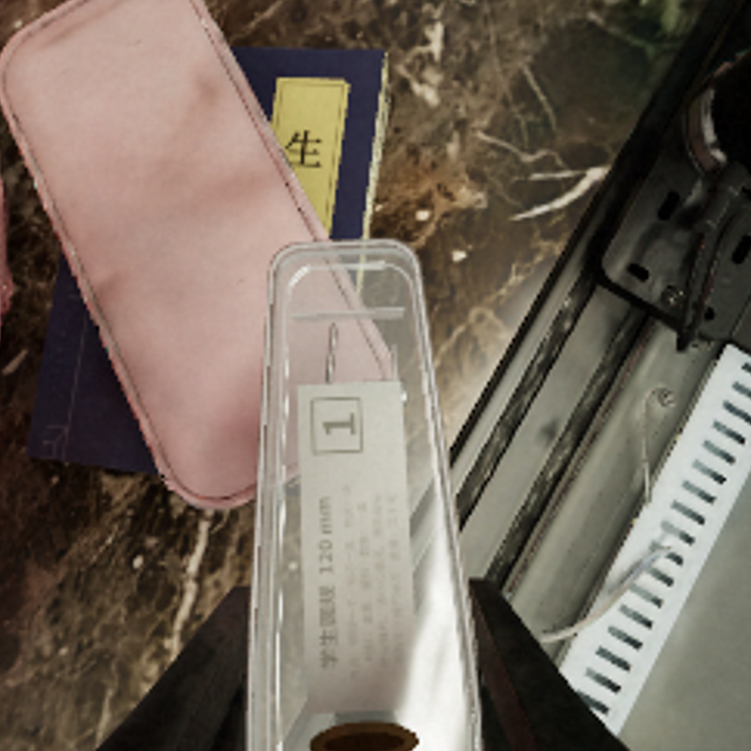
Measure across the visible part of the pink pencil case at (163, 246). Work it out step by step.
True span: about 9.0 cm
Opposite edges: (78, 284), (303, 186)
Span in pixels = sqrt((303 - 78)^2 + (284 - 186)^2) = 245 px
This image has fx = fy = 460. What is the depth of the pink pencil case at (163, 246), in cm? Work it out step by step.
Distance from the camera = focal length * true span / span in pixels = 460 * 9.0 / 245 = 16.9 cm
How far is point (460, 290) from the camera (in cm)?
22.4
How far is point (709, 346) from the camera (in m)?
0.23
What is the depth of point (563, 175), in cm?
23.0
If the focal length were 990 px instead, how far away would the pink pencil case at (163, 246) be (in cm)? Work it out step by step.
Distance from the camera = focal length * true span / span in pixels = 990 * 9.0 / 245 = 36.4 cm
